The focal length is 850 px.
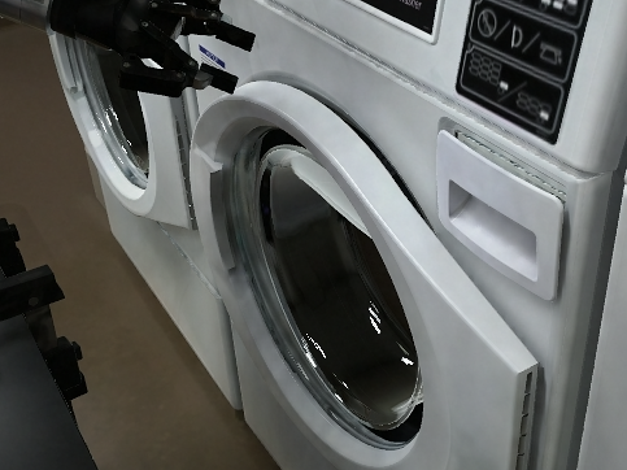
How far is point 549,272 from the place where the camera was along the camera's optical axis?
613 millimetres

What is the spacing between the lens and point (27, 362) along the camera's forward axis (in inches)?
25.20

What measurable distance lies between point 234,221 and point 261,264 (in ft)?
0.23

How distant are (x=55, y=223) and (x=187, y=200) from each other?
3.273 feet

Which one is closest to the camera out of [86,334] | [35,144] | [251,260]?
[251,260]

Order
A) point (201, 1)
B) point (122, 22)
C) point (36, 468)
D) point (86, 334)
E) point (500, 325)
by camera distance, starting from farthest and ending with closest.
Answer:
point (86, 334) → point (201, 1) → point (122, 22) → point (500, 325) → point (36, 468)

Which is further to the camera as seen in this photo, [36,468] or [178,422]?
[178,422]

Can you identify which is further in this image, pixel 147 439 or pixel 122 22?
pixel 147 439

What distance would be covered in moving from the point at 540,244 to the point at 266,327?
592 mm

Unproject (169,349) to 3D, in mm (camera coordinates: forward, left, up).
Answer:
(1761, 294, -234)

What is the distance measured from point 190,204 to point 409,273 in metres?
0.62

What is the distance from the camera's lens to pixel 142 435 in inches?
62.15

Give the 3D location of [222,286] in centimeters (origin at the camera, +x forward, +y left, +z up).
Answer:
(116.9, 12.4, -7.0)

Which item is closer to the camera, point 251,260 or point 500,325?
point 500,325

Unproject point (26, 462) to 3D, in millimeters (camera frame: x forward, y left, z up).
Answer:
(563, 185, -147)

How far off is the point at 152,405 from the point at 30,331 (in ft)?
3.29

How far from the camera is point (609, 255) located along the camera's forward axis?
0.62 metres

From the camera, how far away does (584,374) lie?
682 mm

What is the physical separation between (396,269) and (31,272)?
0.30m

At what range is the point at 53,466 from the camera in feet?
1.83

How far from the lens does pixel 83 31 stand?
2.586 feet

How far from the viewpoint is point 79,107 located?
5.415ft

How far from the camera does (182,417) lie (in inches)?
63.33
